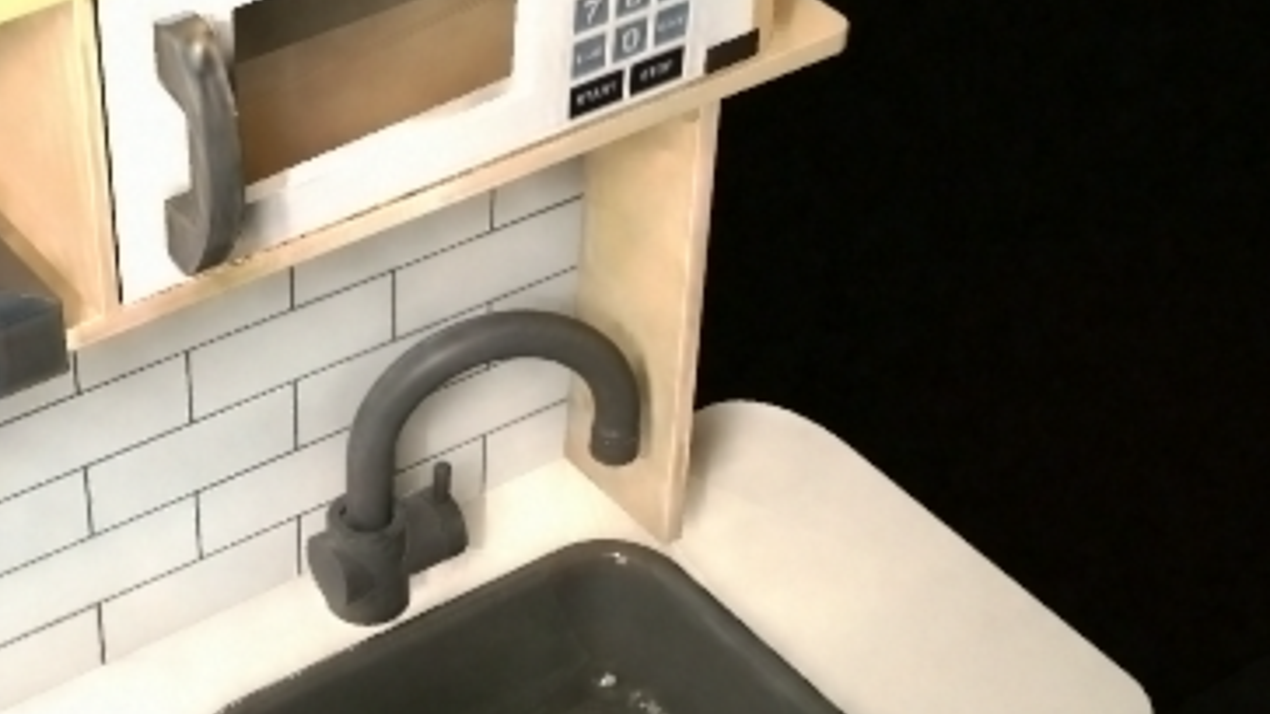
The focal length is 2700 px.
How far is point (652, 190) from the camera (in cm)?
109.8
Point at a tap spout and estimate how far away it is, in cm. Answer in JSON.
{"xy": [554, 327], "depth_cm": 109.1}
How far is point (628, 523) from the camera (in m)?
1.202
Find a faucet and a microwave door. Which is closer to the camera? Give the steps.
Faucet: at (372, 565), depth ≈ 113.5 cm
Microwave door: at (523, 15), depth ≈ 93.2 cm
Compare the depths: 93.2 < 113.5
Answer: microwave door
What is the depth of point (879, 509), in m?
1.203
